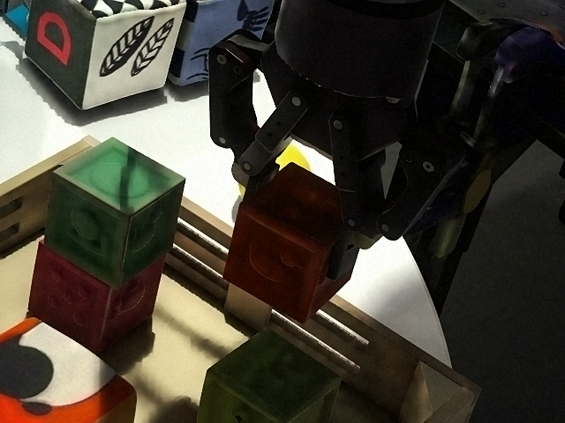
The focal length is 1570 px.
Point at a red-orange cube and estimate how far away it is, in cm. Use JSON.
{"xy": [284, 241], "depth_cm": 81.7}
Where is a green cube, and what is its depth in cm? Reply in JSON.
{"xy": [93, 204], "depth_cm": 86.5}
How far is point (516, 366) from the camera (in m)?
2.13
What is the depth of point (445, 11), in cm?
126.7
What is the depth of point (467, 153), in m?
1.20
